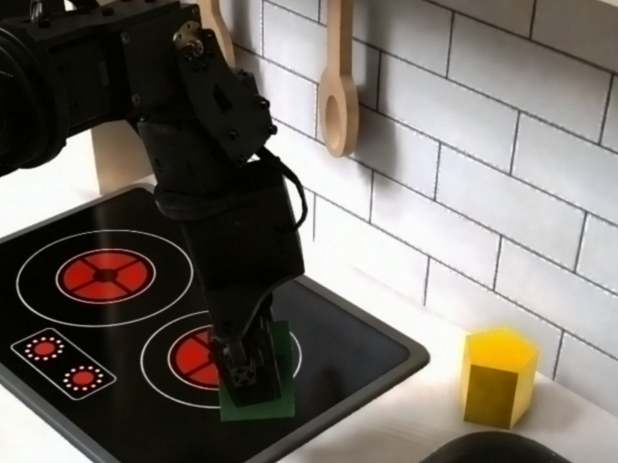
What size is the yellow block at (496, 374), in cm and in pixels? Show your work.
True size ≈ 5.4 cm
Endpoints: (487, 426), (505, 327)
Apparent size = sqrt((505 - 487)^2 + (426 - 327)^2) = 101 px
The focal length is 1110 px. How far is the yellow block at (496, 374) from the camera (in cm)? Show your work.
Depth = focal length * true size / apparent size = 1110 * 5.4 / 101 = 59.3 cm
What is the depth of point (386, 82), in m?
0.62
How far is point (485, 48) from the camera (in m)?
0.56
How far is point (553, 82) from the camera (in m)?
0.54
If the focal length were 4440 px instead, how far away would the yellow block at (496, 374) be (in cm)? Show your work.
Depth = focal length * true size / apparent size = 4440 * 5.4 / 101 = 237.4 cm
